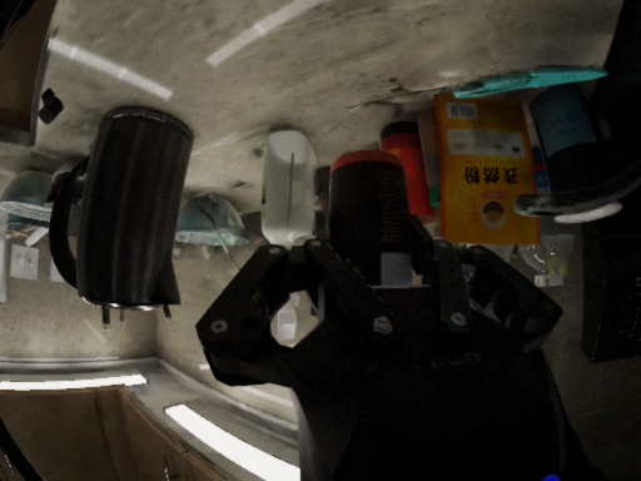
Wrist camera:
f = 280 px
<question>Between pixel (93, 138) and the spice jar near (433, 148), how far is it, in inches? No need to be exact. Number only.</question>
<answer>19</answer>
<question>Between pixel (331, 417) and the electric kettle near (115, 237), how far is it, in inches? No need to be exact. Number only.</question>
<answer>12</answer>
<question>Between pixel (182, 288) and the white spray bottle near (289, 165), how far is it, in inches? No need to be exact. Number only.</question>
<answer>33</answer>
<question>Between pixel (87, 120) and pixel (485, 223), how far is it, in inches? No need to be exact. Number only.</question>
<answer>20</answer>
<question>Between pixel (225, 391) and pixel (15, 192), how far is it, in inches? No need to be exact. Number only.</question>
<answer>32</answer>
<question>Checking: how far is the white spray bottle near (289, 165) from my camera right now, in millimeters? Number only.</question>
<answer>330</answer>
